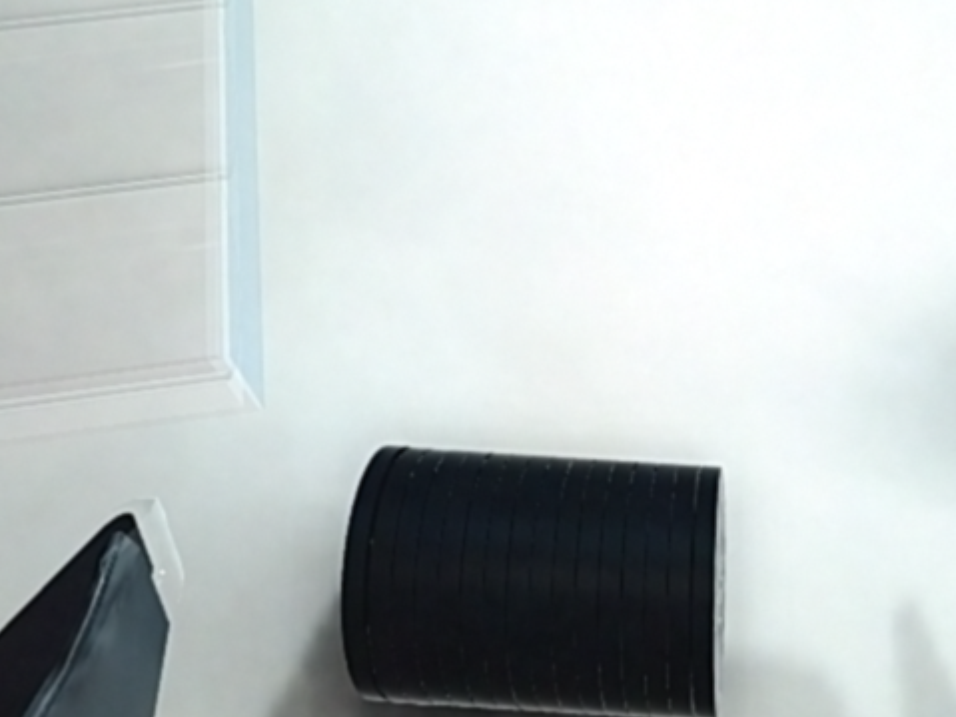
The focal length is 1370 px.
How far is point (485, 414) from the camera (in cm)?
24.9
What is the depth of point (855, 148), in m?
0.28
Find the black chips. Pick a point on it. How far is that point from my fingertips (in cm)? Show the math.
Where the fingertips would meet: at (652, 566), depth ≈ 12.2 cm
Black chips: at (551, 570), depth ≈ 19.8 cm
Ahead = object depth − fingertip depth = 19.8 − 12.2 = 7.6 cm
Right of the fingertips ≈ -1.6 cm
Down from the fingertips ≈ 2.0 cm
Distance = √(ahead² + right² + down²) = √(7.6² + (-1.6)² + 2.0²) = 8.0 cm
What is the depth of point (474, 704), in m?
0.21
